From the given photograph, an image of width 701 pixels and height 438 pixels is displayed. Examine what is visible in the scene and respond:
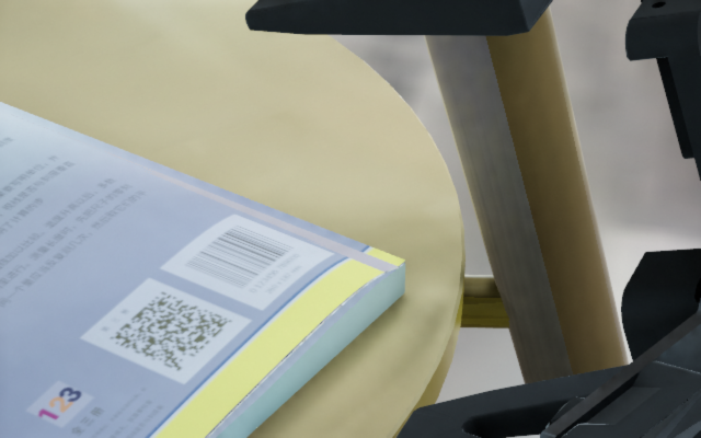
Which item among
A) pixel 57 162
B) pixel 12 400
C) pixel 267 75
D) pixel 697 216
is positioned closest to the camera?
pixel 12 400

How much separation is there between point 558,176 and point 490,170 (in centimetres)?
1.9

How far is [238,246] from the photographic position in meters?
0.62

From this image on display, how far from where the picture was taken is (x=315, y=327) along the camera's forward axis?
1.939 feet

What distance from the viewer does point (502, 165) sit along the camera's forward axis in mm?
614

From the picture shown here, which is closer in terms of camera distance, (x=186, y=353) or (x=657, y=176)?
(x=186, y=353)

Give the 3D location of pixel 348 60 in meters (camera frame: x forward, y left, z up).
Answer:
(0.738, 0.001, 0.053)

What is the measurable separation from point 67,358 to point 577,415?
26.1 cm

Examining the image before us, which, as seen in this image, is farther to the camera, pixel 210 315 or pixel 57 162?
pixel 57 162

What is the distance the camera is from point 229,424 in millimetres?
568

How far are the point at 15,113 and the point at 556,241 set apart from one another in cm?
17.6

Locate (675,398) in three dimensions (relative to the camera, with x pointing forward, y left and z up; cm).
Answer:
(34.2, -5.0, -2.8)

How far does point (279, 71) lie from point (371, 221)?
9.2 centimetres

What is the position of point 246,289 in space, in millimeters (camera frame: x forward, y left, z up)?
(604, 28, -19)

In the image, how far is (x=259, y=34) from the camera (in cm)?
75.2

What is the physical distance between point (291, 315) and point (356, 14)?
0.19 m

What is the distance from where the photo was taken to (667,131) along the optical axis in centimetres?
122.6

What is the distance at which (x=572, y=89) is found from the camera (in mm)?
1261

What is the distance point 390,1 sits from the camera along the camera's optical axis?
1.325ft

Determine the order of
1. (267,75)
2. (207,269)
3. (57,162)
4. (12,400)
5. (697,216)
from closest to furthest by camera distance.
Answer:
1. (12,400)
2. (207,269)
3. (57,162)
4. (267,75)
5. (697,216)

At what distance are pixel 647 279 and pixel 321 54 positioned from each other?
345 mm

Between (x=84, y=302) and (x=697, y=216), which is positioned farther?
(x=697, y=216)

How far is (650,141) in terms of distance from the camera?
1217mm
